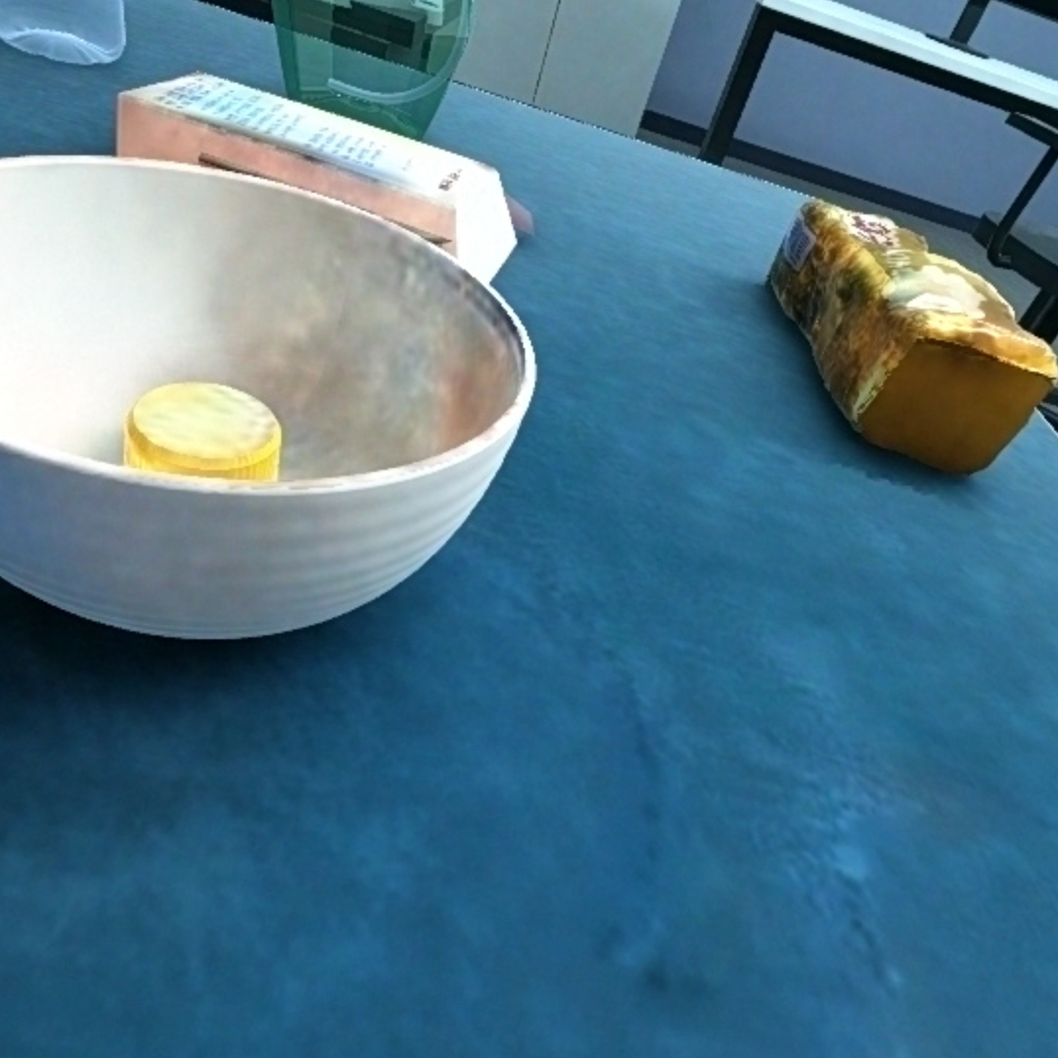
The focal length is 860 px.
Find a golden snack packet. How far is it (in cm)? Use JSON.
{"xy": [919, 370], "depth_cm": 29.5}
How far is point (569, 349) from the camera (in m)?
0.310
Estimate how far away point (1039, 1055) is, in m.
0.148
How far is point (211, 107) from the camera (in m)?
0.313
